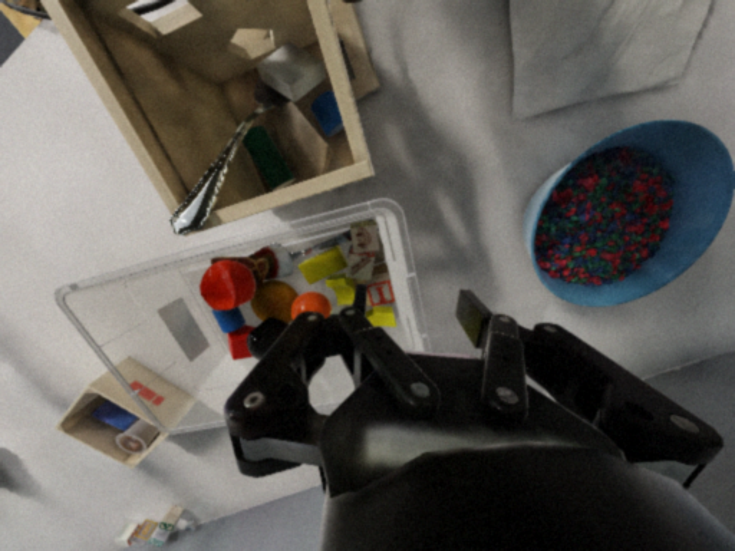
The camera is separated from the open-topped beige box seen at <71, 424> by fifteen inches.
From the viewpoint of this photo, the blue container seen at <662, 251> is ten inches away.
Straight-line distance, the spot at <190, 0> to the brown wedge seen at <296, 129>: four inches.
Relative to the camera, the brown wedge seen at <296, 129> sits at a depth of nine inches.
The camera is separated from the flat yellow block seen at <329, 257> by twelve inches.
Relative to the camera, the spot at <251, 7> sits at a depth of seven inches.
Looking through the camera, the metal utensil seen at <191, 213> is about six inches away.
